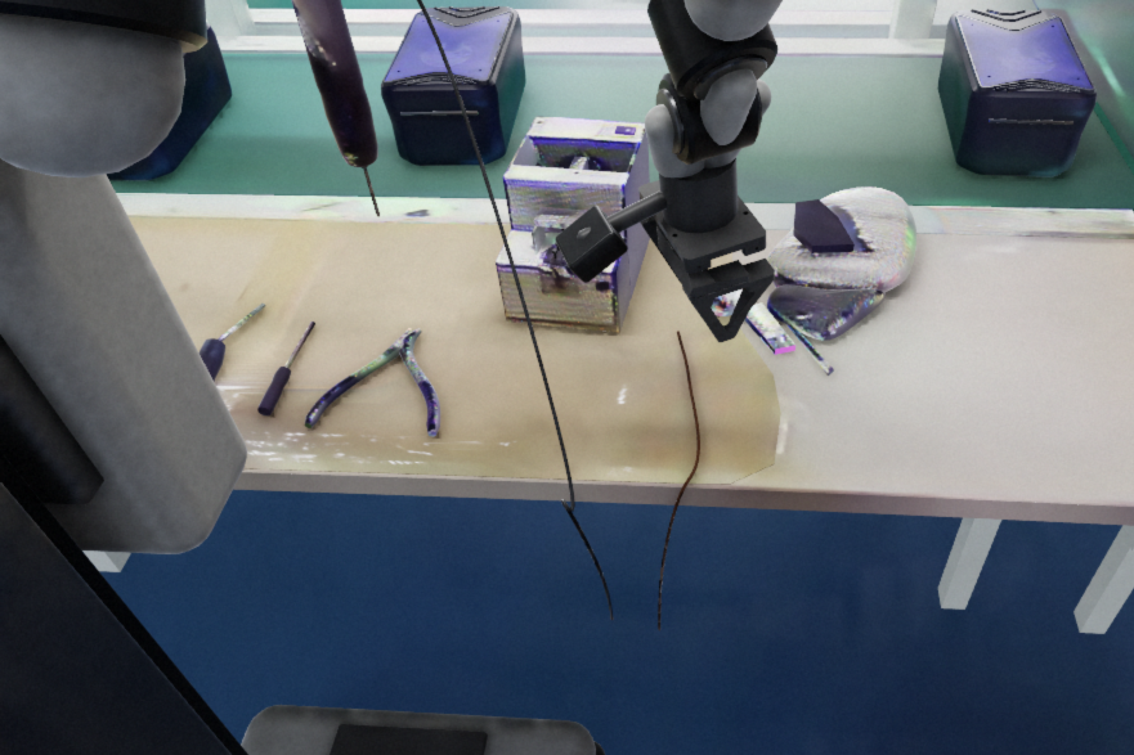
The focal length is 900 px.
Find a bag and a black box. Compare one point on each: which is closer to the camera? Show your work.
Bag: at (829, 234), depth ≈ 89.6 cm
Black box: at (1038, 80), depth ≈ 102.2 cm
Comparison: 89.6 < 102.2
Answer: bag
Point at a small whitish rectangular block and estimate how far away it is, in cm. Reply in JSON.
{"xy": [779, 338], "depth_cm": 86.9}
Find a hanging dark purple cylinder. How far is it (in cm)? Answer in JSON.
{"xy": [348, 135], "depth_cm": 72.3}
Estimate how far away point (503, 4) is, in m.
1.462
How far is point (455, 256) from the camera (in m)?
0.987
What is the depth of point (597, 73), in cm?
128.3
